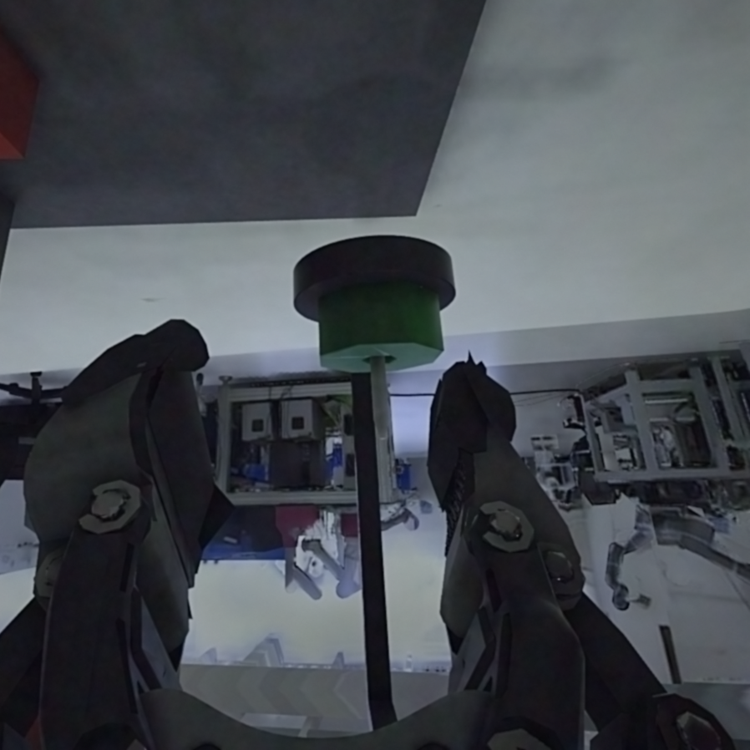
Question: Would you mind estimating how wide the green weight is in inches? Digits only.
Answer: 0.9

Question: From this vantage point, how far off is the green weight in inches? Digits only.
Answer: 5.7

Question: What's the end-to-end length of the green weight in inches? Digits only.
Answer: 1.6

